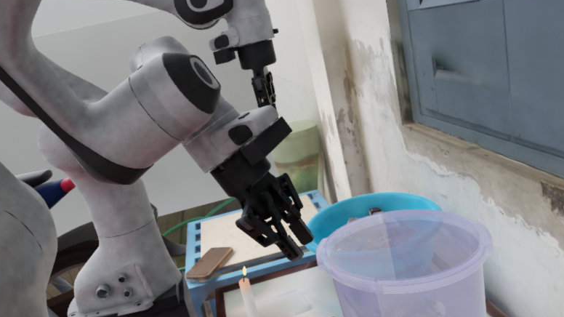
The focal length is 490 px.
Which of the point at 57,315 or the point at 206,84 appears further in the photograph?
the point at 57,315

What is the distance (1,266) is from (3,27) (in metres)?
0.277

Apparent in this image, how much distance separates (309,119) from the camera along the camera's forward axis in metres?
1.942

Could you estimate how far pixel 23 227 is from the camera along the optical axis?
12.46 inches

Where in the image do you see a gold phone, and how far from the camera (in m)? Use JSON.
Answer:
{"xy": [215, 253], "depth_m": 1.376}

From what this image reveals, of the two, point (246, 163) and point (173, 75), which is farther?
point (246, 163)

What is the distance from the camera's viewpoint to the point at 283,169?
1.897 meters

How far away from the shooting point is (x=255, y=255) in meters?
1.339

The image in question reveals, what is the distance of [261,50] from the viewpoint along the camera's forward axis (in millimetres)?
975

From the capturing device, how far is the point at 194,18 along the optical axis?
935 millimetres

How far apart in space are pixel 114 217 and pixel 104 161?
14.64 inches

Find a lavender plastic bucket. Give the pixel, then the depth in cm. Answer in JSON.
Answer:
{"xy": [379, 257], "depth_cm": 69.9}

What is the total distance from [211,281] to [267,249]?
0.601 feet

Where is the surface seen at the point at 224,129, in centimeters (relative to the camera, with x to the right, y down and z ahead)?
(-7.3, -3.6, 62.3)

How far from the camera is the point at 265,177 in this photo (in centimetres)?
69.5

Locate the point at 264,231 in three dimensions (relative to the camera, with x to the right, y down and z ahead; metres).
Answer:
(-0.023, 0.096, 0.637)

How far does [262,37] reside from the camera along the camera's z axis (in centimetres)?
96.4

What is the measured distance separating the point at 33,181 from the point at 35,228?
1.229 meters

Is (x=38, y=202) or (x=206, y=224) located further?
(x=206, y=224)
